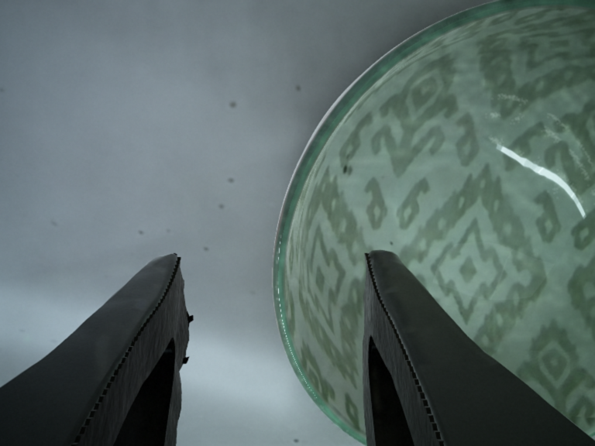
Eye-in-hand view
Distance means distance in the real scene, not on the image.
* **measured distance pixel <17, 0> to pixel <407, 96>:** 4 inches
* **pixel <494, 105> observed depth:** 7 inches
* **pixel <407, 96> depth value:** 7 inches
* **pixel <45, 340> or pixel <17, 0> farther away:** Pixel <45, 340>
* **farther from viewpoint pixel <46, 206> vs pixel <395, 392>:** Pixel <46, 206>
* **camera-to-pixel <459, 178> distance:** 8 inches
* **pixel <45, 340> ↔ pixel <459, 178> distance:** 5 inches
